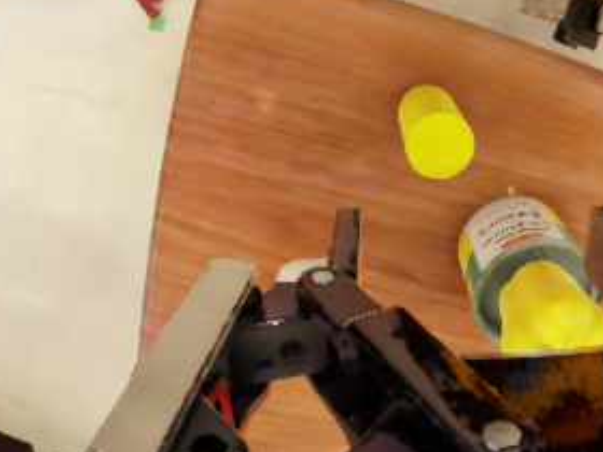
For this image, determine the depth of point (360, 80). Answer in a sentence.

The camera depth at point (360, 80) is 28.2 centimetres.

Quick one: depth of point (20, 295)? Answer in a sentence.

The z-distance from the camera to point (20, 295) is 135.3 centimetres.

What depth would a depth sensor at the camera report for point (356, 46)? Answer in a sentence.

Measured from the camera, point (356, 46) is 27.5 centimetres away.

